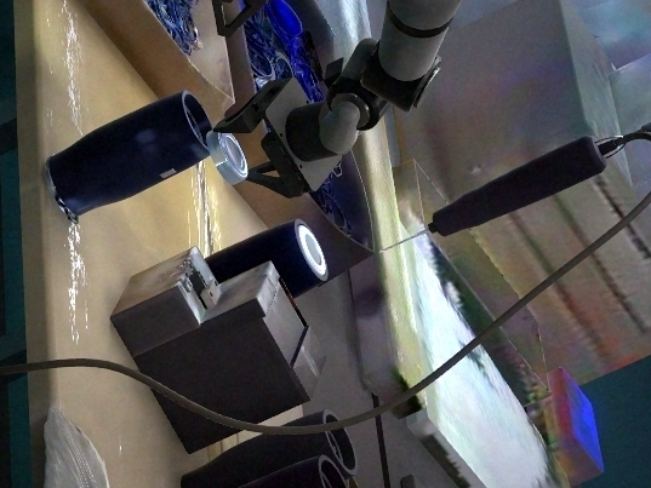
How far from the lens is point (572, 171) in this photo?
11.947 ft

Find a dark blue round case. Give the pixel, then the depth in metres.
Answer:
[178, 127], 3.671 metres

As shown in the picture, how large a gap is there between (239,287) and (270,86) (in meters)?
0.263

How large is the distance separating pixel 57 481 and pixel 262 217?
3.259 feet

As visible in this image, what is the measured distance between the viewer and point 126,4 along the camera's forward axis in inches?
160.29

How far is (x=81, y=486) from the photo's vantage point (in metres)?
3.412

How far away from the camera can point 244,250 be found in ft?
12.659

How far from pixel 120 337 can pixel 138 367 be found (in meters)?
0.038

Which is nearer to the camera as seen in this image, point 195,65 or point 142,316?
point 142,316

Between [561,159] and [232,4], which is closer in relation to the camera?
[561,159]

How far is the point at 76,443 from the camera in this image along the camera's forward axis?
345.2 cm

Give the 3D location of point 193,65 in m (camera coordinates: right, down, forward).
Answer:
(-0.153, -0.206, 4.145)

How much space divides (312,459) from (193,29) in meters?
0.871

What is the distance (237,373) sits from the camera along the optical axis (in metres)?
3.723

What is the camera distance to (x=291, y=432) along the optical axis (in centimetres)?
346.8

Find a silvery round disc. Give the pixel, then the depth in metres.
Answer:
(227, 149), 3.632 metres

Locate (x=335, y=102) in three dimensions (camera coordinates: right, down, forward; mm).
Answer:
(9, -139, 3500)

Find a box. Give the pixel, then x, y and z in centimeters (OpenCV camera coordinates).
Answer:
[187,329], at (-14.3, 8.9, 371.3)

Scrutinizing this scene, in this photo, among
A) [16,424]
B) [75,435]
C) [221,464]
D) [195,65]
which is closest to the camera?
[75,435]

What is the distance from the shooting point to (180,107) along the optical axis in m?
3.676
